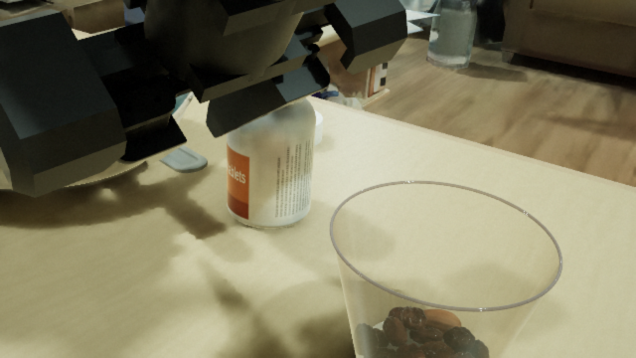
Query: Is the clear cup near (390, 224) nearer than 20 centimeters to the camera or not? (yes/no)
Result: No
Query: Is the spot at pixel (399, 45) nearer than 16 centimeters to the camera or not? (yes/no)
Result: No
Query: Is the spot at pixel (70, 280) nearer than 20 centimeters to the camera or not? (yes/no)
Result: No
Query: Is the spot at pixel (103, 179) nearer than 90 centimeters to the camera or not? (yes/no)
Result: Yes
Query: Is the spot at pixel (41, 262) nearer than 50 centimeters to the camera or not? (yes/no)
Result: Yes
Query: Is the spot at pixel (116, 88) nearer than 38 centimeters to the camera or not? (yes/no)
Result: Yes
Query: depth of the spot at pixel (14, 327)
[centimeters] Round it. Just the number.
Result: 28
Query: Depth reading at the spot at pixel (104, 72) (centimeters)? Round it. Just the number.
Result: 23
